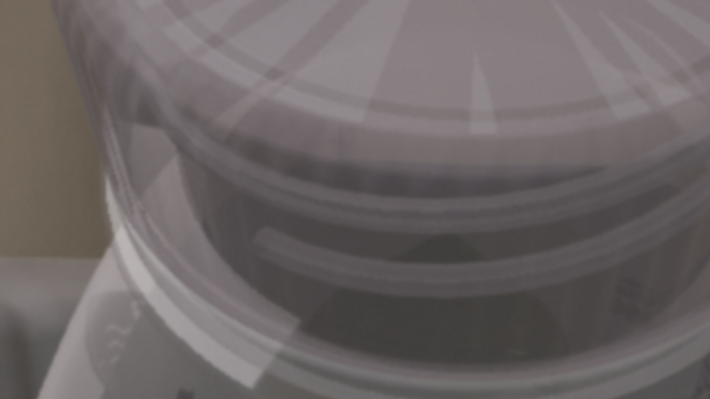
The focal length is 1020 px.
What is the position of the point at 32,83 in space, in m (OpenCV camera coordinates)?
(-0.116, -0.042, 0.375)

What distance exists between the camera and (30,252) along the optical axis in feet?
1.21

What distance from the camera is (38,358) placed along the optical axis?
0.594 ft

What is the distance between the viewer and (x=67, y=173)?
35.6 centimetres

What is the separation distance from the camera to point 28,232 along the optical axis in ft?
1.22

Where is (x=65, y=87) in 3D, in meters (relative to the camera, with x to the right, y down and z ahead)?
(-0.100, -0.039, 0.360)

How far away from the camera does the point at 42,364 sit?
181 millimetres

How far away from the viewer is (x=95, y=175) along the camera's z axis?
345 mm

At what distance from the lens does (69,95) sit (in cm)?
35.8

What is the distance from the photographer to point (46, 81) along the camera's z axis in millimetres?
369

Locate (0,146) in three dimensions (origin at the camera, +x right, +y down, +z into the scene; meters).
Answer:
(-0.130, -0.020, 0.387)

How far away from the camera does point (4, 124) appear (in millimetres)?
386
